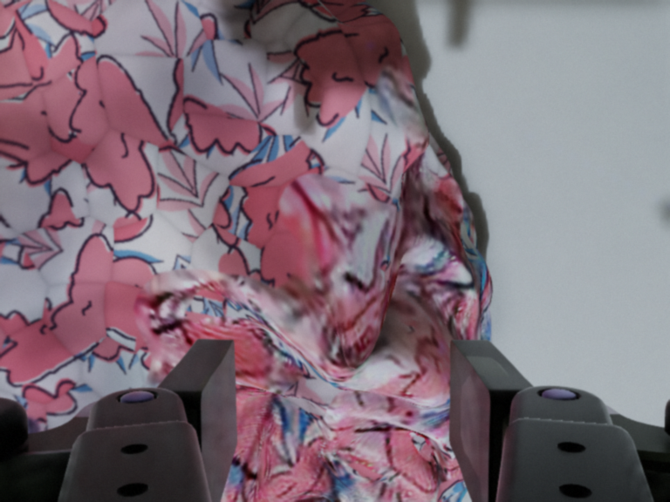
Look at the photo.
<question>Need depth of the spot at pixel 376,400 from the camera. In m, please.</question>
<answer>0.242 m</answer>
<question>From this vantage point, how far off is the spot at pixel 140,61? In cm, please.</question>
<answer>23.7 cm</answer>
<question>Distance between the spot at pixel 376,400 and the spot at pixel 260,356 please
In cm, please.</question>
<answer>4.4 cm</answer>
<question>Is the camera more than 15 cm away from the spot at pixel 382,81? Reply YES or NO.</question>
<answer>YES</answer>
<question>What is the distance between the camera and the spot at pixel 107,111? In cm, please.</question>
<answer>23.9 cm</answer>
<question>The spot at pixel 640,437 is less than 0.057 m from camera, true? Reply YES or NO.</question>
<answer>NO</answer>
